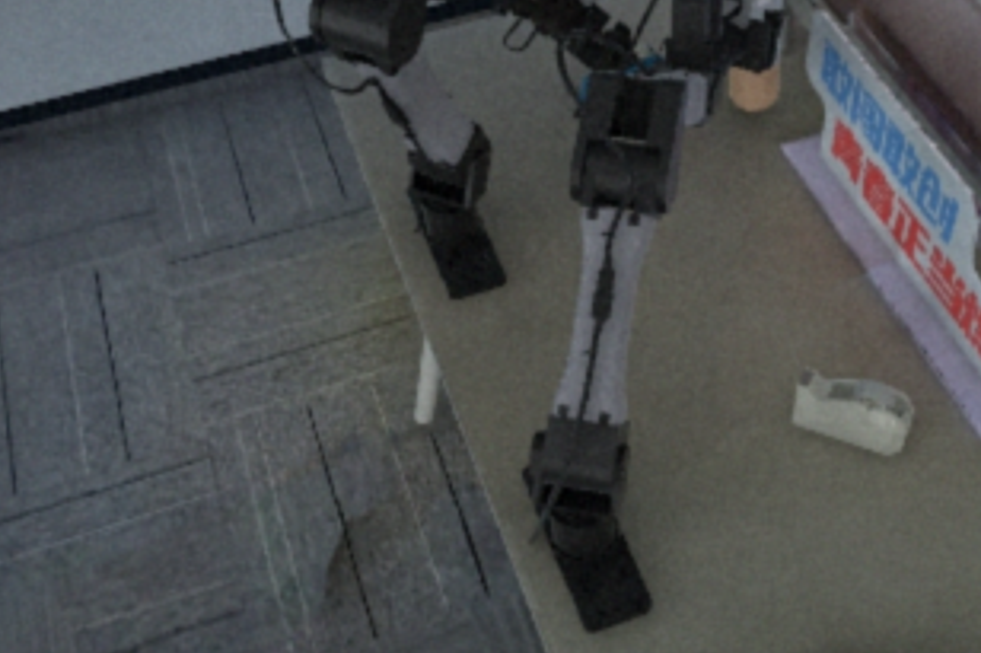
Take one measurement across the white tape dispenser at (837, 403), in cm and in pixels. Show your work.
Actual size ~ 11.8 cm
Endpoints: (796, 390), (907, 427)
Apparent size = sqrt((907 - 796)**2 + (427 - 390)**2) = 117 px
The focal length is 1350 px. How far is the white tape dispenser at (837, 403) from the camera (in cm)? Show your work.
Distance from the camera = focal length * actual size / apparent size = 1350 * 11.8 / 117 = 136.2 cm
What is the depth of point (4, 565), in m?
2.203
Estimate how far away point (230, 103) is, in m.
2.981
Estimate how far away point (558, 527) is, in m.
1.275
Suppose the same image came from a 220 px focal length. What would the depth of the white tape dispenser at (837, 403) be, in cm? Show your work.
Distance from the camera = focal length * actual size / apparent size = 220 * 11.8 / 117 = 22.2 cm
